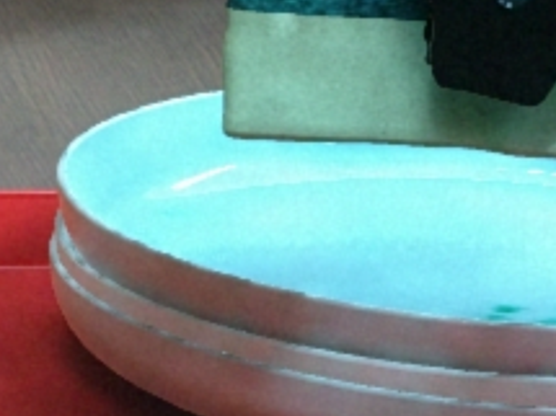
### Which one is deeper in the image, point (515, 94) or point (422, 378)?
point (422, 378)

### camera to the plate at (234, 388) distance pls
Give it in meters.
0.929 meters

### Where along the depth axis is point (153, 164), counting from the camera in meters?
1.042 meters

### Let me know the depth of point (280, 319). Give it in meters.
0.921 meters

### In this image, is point (117, 290) over 1.4 meters away from the camera? Reply YES or NO.
NO

### What is the distance between the camera and point (143, 399) in meters?
0.978 meters

### Tell me the distance from the camera to point (73, 363). Give it in meters.
0.998 meters

